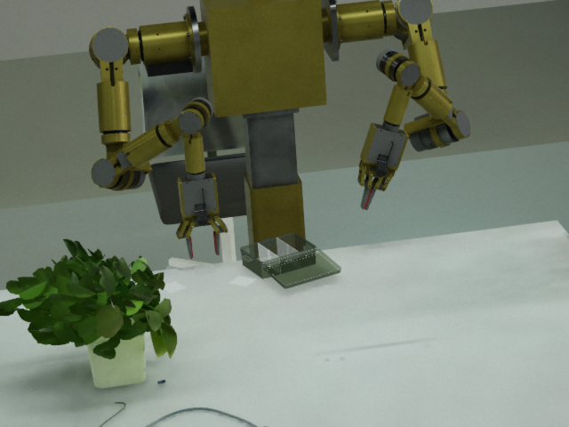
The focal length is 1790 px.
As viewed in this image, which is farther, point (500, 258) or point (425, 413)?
point (500, 258)

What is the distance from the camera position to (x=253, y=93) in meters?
4.667

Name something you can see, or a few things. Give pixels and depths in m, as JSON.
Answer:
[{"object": "clear plastic box", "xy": [313, 259], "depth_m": 4.435}, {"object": "green potted plant", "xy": [116, 318], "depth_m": 3.772}]

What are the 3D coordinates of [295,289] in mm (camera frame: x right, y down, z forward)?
(27, 185, 4353)

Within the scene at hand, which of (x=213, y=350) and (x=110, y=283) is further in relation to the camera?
(x=213, y=350)

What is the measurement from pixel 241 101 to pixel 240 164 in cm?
132.9

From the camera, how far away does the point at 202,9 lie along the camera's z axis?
468.0 cm

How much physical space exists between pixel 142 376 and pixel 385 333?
573mm

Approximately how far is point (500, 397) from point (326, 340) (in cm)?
48.0

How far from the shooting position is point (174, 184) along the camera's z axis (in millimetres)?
5856

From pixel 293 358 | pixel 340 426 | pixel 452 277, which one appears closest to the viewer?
pixel 340 426

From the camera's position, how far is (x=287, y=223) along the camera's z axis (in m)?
4.828

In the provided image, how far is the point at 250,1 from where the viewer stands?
15.137 ft

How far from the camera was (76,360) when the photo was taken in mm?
4072

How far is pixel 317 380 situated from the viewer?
3.911 meters

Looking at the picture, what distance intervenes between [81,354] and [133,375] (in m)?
0.214

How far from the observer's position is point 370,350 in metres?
4.025

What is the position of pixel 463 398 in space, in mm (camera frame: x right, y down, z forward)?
(379, 392, 3792)
